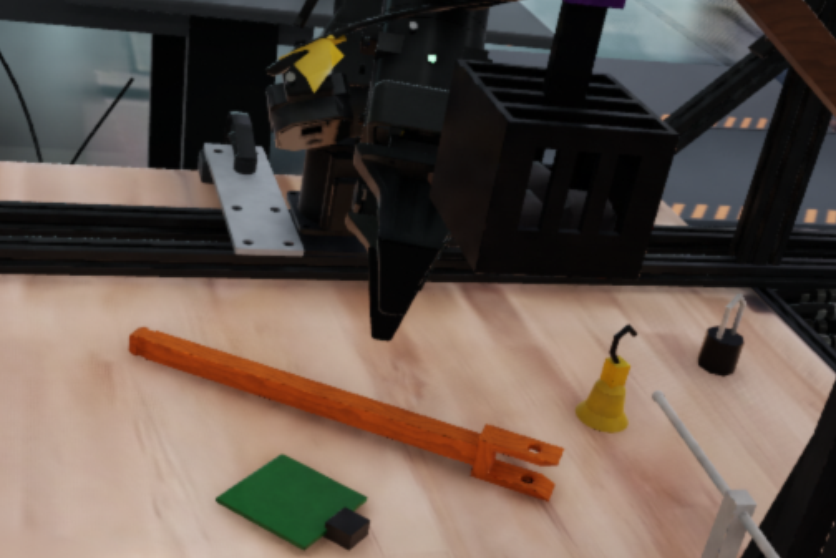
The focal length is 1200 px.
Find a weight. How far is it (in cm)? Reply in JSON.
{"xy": [720, 337], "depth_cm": 85.5}
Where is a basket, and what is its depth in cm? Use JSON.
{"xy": [481, 125], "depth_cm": 38.1}
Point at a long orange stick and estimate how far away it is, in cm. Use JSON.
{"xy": [221, 371], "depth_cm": 73.5}
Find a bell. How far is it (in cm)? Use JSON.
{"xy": [589, 412], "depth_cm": 77.5}
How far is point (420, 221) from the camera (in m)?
0.559
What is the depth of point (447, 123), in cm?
41.4
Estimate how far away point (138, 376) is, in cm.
73.5
